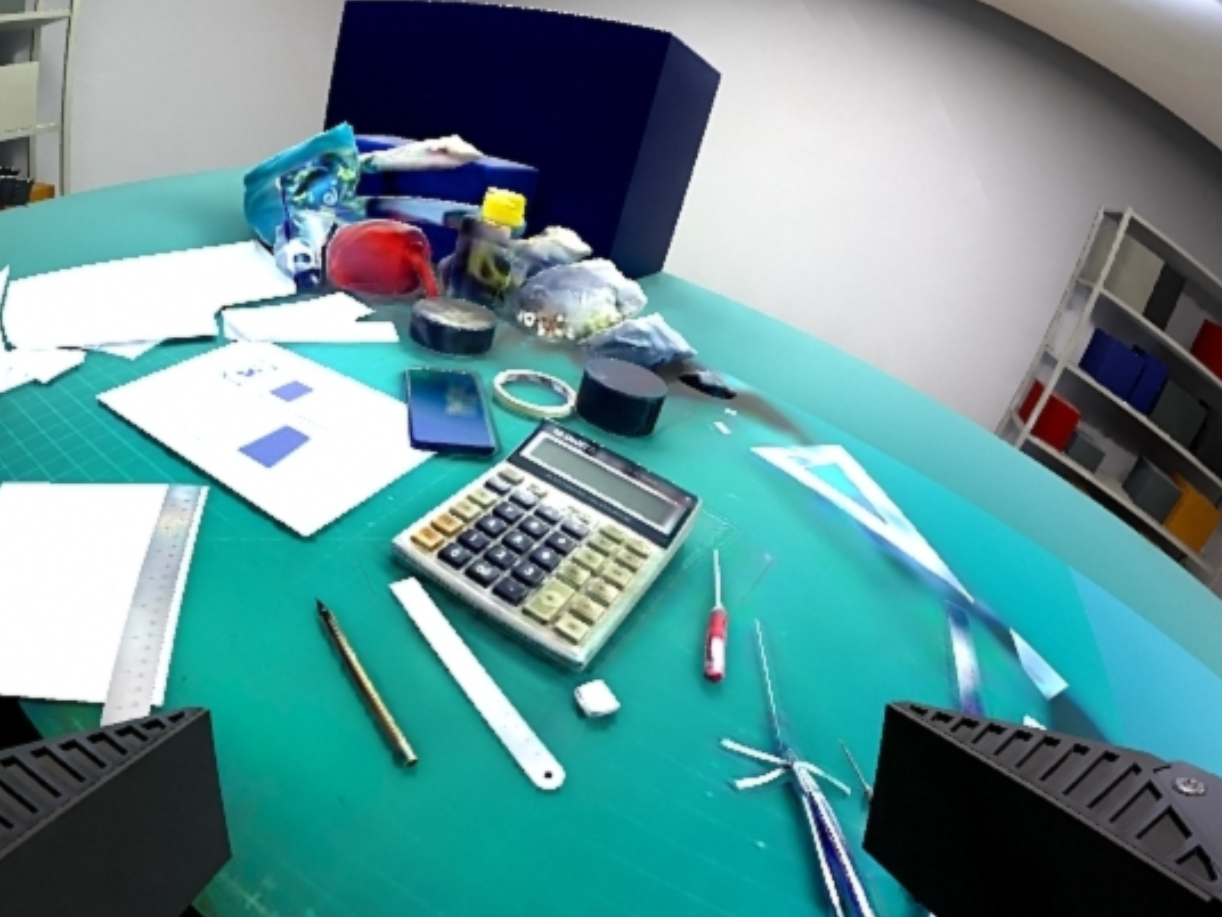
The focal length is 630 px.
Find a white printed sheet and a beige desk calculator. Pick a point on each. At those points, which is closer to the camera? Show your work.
White printed sheet: pixel (304, 411), depth ~ 55.6 cm
Beige desk calculator: pixel (530, 521), depth ~ 46.2 cm
Compare the depths: 46.2 < 55.6
Closer to the camera: beige desk calculator
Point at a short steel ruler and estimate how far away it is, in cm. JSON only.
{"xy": [507, 719], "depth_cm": 34.8}
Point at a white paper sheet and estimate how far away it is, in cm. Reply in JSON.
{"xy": [55, 553], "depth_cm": 35.4}
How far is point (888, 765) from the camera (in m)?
0.085
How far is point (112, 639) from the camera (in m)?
0.319
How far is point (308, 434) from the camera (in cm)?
52.8
